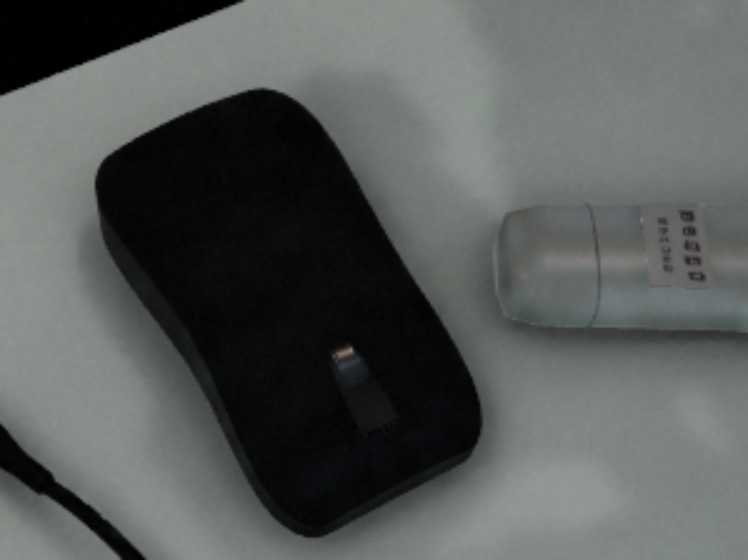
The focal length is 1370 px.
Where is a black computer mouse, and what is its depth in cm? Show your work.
Position in the image: (379, 386)
Edge pixels: (174, 117), (400, 495)
Span in pixels = √((400 − 174)² + (495 − 117)²) = 440 px
Real span ≈ 11.4 cm
Distance = focal length × real span ÷ span in pixels = 1370 × 11.4 ÷ 440 = 35.5 cm
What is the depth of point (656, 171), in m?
0.389
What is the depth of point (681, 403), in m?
0.358
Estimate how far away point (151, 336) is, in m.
0.369
